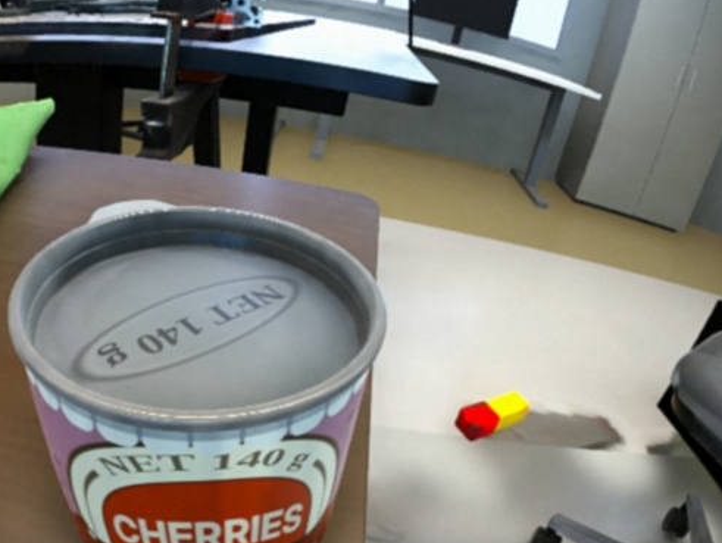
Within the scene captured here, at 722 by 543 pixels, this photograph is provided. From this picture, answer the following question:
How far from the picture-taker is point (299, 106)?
1.425 ft

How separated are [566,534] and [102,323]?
96.2 centimetres

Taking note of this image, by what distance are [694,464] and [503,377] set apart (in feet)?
2.007

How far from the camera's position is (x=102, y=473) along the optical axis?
66mm

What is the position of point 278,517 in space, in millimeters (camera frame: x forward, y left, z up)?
(79, 14, -40)

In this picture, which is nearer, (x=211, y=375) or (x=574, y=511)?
(x=211, y=375)

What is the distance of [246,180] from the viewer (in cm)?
29.3

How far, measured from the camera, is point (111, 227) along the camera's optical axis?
3.99 inches

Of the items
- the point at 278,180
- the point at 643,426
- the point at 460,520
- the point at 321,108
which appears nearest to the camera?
the point at 278,180

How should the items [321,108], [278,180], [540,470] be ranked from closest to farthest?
[278,180]
[321,108]
[540,470]

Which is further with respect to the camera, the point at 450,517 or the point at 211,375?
the point at 450,517

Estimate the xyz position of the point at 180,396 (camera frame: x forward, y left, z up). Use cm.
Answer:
(7.3, 2.7, -1.8)

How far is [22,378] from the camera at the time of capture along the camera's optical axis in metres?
0.128

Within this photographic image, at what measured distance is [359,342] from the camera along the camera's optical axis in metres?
0.094

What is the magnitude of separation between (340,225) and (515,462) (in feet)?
3.318

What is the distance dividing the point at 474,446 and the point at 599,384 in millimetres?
552

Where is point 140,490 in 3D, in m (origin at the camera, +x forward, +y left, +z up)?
(0.067, 0.032, -0.031)

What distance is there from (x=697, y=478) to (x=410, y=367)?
85.1 cm

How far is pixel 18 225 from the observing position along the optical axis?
0.203 metres

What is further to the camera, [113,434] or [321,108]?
[321,108]

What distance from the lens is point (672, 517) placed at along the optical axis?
920 millimetres

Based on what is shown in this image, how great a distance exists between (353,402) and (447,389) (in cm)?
125.7

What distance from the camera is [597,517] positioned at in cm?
97.0
